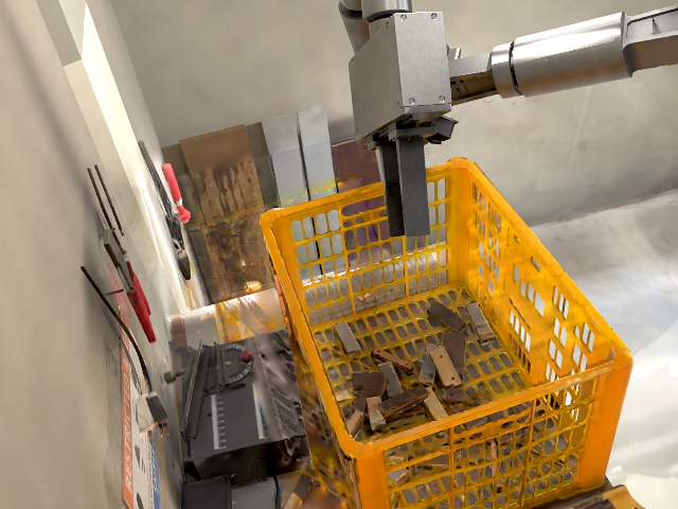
### Which one is deeper in the image, the point at column 210, row 259 or the black box-shaped machine at column 245, row 428?
Options: the point at column 210, row 259 | the black box-shaped machine at column 245, row 428
the point at column 210, row 259

### Measure how far the yellow plastic basket at column 604, row 411 and the black box-shaped machine at column 245, row 428 are from each other.
Options: 16.5 inches | 10.1 inches
16.5 inches

### Checking: how far is the yellow plastic basket at column 604, row 411 from my camera right now?
Options: 60.8 inches | 29.3 inches | 126.5 inches | 262.9 inches
29.3 inches

### Estimate, in the real 3D scene, the distance from the point at column 449, row 258 to the flat rectangular block at column 441, row 366.
Options: 1.3 inches | 2.3 inches | 7.3 inches | 4.1 inches
7.3 inches

### whats closer to the camera the flat rectangular block at column 441, row 366 or the point at column 342, row 178
Options: the point at column 342, row 178 | the flat rectangular block at column 441, row 366
the flat rectangular block at column 441, row 366

